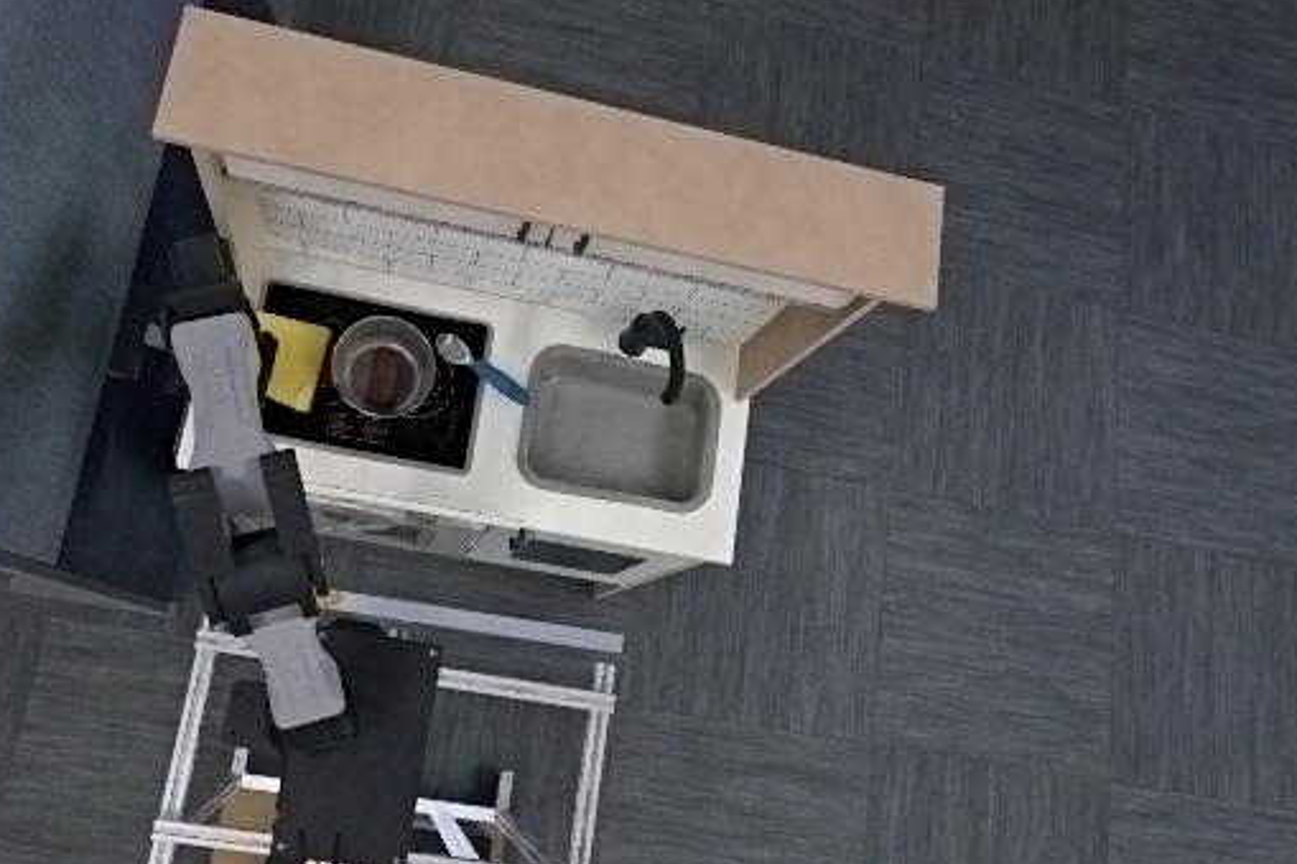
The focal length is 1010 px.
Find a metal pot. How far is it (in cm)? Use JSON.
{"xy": [416, 391], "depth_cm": 119.4}
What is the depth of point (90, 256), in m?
1.165
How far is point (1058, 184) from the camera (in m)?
2.248
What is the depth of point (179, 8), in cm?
131.2
